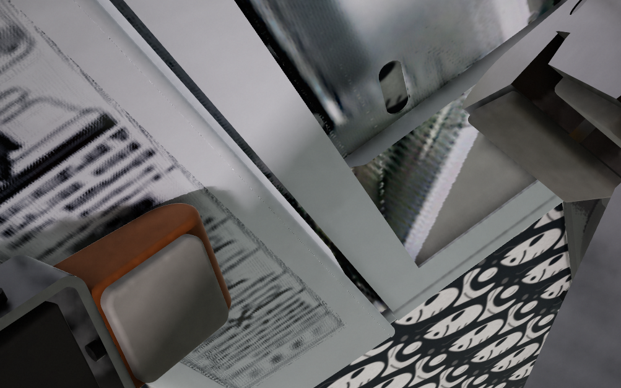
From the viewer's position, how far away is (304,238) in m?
0.201

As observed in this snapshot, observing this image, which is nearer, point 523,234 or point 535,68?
point 535,68

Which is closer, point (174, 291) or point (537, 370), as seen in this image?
point (537, 370)

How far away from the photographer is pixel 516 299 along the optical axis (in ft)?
1.676

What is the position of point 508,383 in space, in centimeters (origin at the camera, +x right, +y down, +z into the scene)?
(16.3, 15.6, 62.2)

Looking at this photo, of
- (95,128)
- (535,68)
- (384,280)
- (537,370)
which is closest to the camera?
(537,370)

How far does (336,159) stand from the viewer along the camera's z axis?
0.620ft

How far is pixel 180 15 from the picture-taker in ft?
0.458

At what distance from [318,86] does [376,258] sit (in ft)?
0.224

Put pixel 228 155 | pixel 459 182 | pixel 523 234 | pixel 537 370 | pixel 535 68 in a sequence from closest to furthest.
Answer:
pixel 537 370, pixel 535 68, pixel 228 155, pixel 459 182, pixel 523 234

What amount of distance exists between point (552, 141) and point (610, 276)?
0.083 metres

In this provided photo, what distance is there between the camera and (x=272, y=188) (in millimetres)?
196

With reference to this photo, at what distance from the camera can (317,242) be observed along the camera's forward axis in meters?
0.214

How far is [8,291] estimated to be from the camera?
0.136 metres

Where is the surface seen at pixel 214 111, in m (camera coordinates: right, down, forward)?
(-0.032, -0.027, 0.250)

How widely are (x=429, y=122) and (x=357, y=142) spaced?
1.13 inches

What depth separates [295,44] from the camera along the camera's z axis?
0.807 feet

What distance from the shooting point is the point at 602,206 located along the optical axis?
40.7 centimetres

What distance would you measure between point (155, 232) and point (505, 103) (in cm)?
7.4

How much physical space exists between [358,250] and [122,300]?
3.73 inches

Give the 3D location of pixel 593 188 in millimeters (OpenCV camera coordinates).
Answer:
(50, -1, 133)

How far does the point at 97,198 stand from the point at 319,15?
0.113m

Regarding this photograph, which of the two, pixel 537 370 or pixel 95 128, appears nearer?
pixel 537 370
